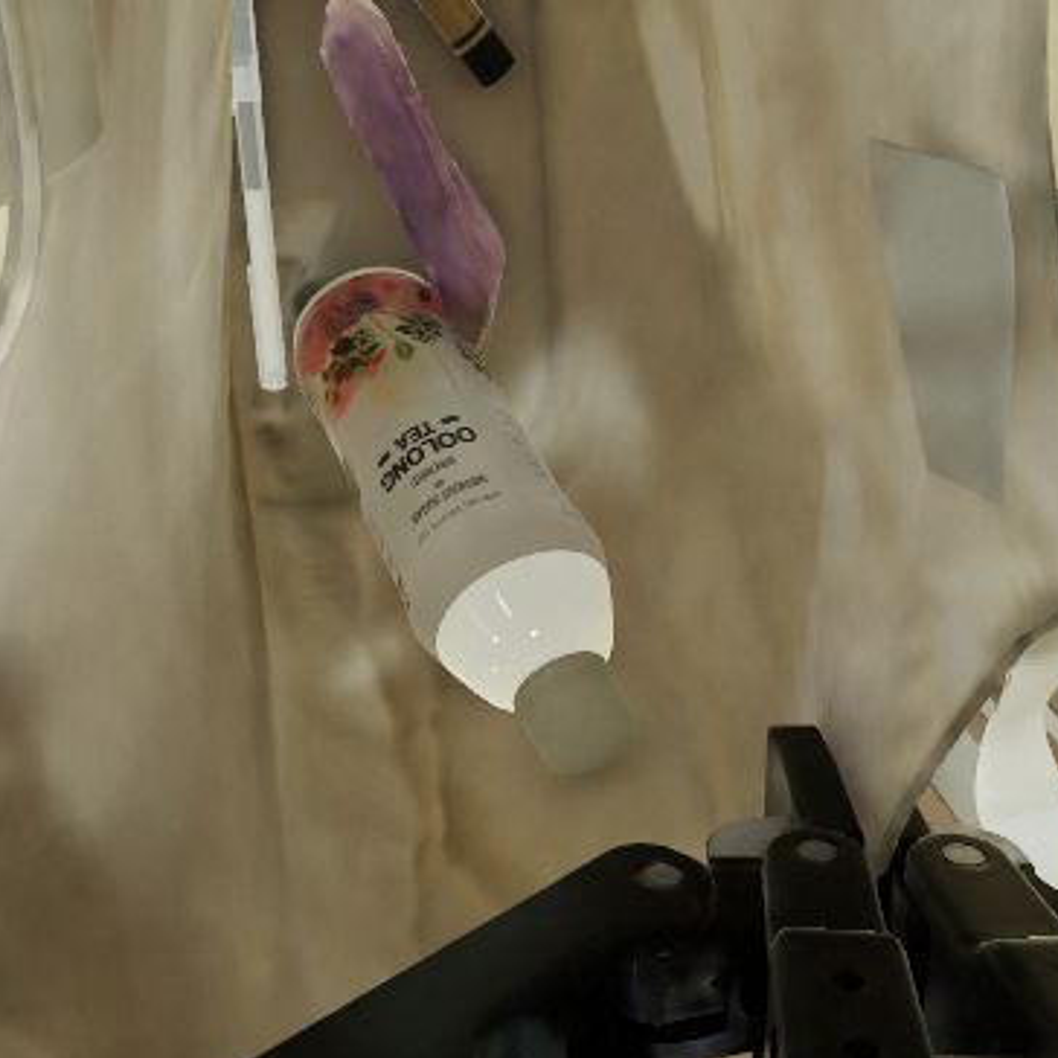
Relative to the camera, the pen near (x=254, y=175) sits at a depth of 38.5 centimeters.
From the image, the width of the bottle near (x=382, y=385) is estimated at 6.1 centimeters.
